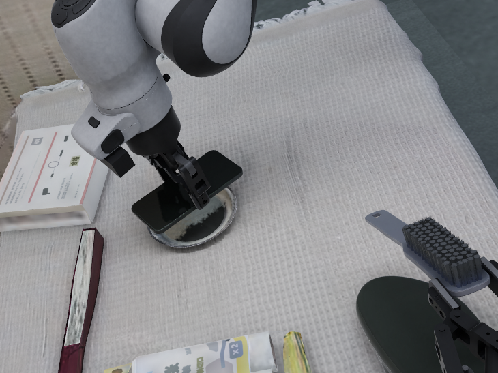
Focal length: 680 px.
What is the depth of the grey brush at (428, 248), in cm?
62.2
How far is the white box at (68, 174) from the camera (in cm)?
115.0
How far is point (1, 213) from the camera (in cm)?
109.3
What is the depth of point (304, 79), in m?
1.160
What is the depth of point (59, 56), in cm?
143.3
